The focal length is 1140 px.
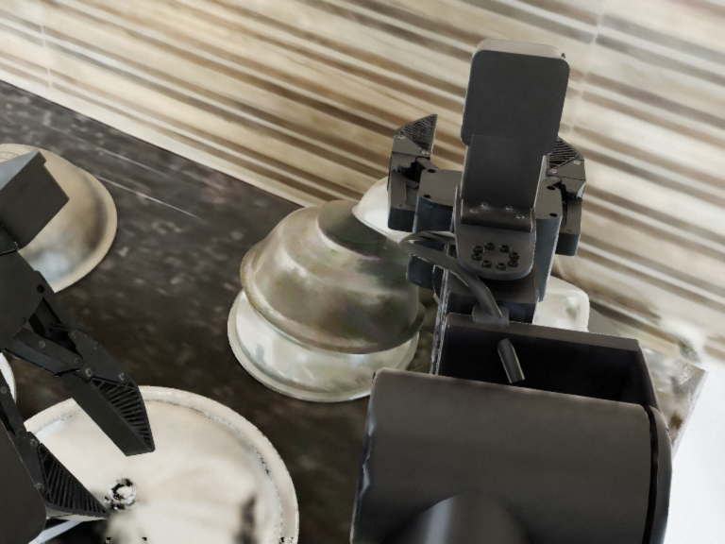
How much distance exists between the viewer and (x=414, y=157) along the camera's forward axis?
692 mm

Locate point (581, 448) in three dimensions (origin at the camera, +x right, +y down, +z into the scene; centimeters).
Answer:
(8.4, 6.8, 43.7)

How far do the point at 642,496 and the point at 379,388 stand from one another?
109 mm

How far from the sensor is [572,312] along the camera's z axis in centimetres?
81.5

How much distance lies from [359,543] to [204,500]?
300 mm

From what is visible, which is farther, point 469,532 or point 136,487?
point 136,487

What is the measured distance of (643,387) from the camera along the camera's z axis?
47.8 centimetres

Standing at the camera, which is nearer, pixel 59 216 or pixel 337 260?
pixel 337 260

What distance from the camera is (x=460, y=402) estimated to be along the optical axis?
449 mm

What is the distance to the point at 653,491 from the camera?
432mm

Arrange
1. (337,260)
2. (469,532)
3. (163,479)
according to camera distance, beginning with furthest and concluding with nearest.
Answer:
(337,260) > (163,479) > (469,532)

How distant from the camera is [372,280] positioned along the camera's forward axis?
2.835 ft

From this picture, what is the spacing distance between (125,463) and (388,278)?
249 mm

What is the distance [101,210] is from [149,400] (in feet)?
0.854

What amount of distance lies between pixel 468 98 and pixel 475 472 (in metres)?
0.191

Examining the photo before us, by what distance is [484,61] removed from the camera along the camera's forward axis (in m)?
0.531

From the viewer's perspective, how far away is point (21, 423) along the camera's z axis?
644mm

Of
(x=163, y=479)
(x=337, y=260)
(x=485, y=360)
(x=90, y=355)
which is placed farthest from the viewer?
(x=337, y=260)

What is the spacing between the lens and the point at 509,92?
21.10 inches

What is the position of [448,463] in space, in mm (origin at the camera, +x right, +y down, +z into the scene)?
(33, 73, 435)

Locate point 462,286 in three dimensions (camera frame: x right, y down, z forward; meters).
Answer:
(0.045, 0.007, 0.514)

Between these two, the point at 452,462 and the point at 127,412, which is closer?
the point at 452,462

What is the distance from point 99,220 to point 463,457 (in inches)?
24.58
